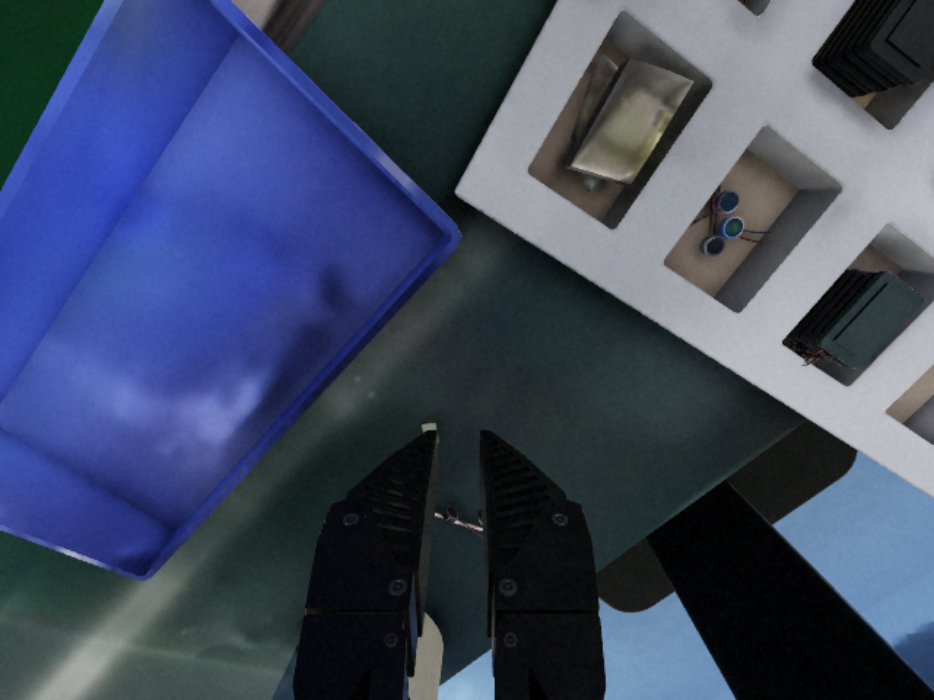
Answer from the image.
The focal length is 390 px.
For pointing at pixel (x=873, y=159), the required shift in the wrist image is up.
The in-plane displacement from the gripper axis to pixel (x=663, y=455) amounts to 11 centimetres right and 3 centimetres down.
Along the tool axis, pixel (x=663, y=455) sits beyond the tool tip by 5 centimetres.
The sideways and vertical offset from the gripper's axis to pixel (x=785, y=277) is 14 centimetres right and 7 centimetres up.
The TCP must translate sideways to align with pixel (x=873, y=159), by 16 centimetres right.
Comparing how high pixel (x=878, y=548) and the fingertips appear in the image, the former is lower.
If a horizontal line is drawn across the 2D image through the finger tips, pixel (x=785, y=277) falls above it.
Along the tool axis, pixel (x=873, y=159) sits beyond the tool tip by 3 centimetres.
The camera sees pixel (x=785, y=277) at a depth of 16 centimetres.
